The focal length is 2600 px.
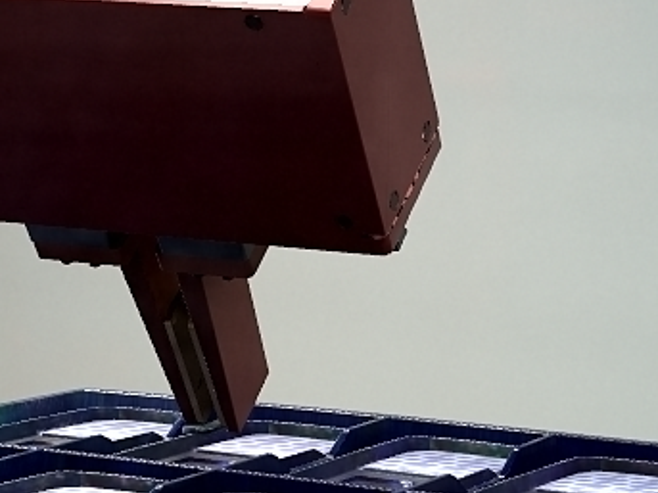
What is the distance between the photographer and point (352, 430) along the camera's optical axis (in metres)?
0.935

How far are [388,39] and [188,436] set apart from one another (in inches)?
14.15

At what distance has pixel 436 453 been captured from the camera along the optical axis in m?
0.943

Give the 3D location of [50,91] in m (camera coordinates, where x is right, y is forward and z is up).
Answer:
(-0.066, 0.617, 0.037)

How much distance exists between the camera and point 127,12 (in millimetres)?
590

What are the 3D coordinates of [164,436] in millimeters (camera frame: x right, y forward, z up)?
(-61, 965, -71)

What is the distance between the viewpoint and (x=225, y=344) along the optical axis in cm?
68.1

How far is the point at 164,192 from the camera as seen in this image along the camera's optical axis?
628 millimetres

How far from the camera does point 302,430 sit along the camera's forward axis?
3.193ft

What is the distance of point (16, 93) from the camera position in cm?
62.1

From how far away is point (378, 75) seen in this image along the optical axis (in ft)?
1.968

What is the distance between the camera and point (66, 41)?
0.603 m

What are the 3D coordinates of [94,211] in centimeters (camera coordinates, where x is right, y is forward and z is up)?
(-5.8, 64.1, 0.8)
